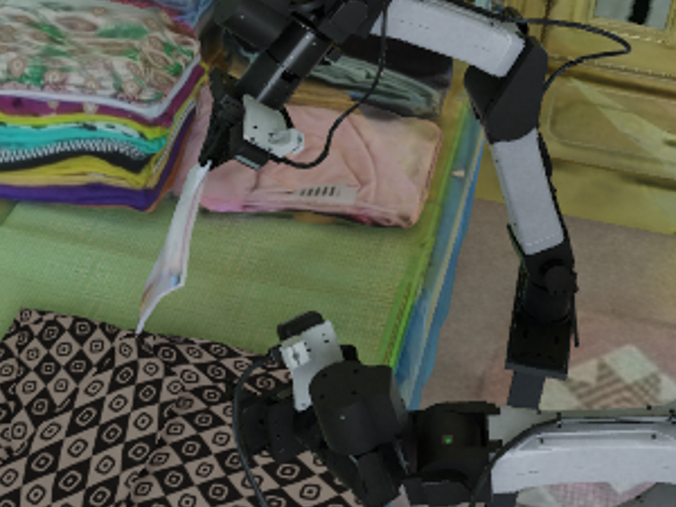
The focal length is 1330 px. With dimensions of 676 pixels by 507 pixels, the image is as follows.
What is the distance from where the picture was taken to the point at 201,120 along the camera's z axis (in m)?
2.073

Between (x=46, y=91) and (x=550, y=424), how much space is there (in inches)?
39.39

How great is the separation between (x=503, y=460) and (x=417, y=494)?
8.0cm

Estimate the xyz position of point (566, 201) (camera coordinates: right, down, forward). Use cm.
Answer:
(46.3, -10.6, 272.1)

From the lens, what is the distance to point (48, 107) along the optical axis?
6.143 ft

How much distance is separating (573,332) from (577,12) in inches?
34.24

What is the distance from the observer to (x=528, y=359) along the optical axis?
1731mm

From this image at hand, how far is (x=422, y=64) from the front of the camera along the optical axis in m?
2.195

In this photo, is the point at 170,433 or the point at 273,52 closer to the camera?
the point at 273,52

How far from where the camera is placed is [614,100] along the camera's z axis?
8.363ft

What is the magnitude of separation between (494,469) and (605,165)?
1588mm

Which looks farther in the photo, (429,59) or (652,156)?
(652,156)

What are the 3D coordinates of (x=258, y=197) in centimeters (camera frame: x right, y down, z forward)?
(-11.7, -8.3, 195.2)

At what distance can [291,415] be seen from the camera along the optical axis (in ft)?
4.055

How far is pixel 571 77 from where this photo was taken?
8.330ft

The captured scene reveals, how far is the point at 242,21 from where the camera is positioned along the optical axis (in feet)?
4.515

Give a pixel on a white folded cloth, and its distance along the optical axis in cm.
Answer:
(167, 258), 152.1 cm

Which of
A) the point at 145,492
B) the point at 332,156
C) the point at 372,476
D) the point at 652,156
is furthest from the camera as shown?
the point at 652,156
